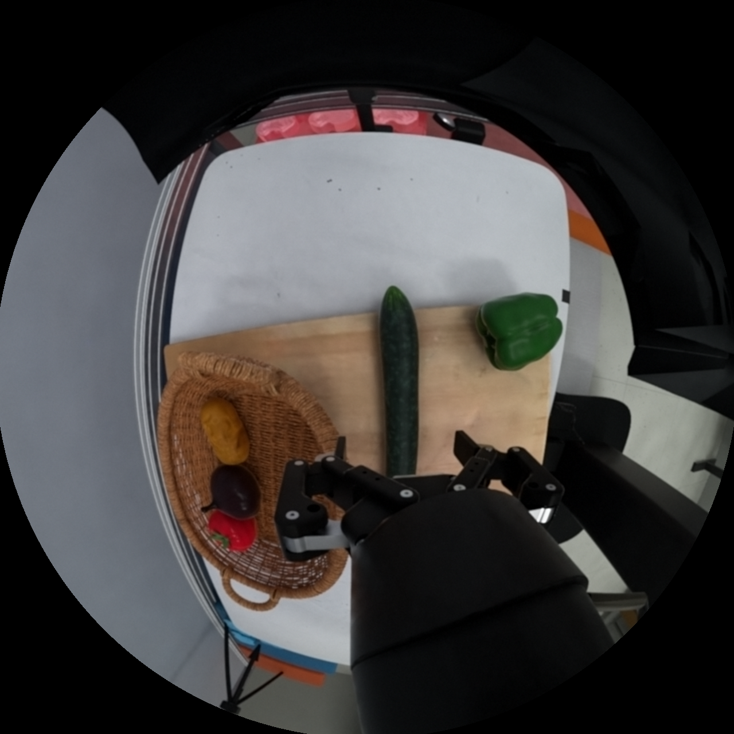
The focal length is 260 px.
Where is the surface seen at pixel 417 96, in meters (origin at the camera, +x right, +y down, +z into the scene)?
(0.098, -0.523, 0.289)

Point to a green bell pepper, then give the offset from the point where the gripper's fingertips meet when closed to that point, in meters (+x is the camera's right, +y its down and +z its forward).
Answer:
(523, 342), offset (0.111, -0.081, -0.009)

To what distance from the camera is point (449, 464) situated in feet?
0.97

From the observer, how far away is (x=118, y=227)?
0.30 meters

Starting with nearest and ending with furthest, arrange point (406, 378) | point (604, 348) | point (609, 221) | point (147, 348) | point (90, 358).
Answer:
point (609, 221) < point (406, 378) < point (90, 358) < point (147, 348) < point (604, 348)

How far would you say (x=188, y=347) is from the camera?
0.33 m

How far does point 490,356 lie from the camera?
24.6cm

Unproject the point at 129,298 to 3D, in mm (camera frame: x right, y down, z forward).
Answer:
(-537, -155, 389)

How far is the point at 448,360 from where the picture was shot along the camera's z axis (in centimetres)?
28.0

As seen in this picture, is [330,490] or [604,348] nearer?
[330,490]

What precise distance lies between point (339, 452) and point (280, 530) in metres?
0.08

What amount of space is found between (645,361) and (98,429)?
27.63 inches

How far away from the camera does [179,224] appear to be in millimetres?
427

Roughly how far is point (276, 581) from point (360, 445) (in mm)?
281

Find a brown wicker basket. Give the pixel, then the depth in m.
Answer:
(265, 378), 0.202 m

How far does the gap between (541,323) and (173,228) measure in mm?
707

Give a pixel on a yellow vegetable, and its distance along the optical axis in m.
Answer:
(229, 441), 0.275 m

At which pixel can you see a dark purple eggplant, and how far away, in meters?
[232,490], 0.264 meters

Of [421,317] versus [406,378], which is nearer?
[406,378]

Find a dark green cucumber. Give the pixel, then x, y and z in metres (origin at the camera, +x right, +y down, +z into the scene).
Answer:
[397, 423], at (0.031, 0.057, 0.255)

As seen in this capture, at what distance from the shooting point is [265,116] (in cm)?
35.3

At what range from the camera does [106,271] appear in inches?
12.08
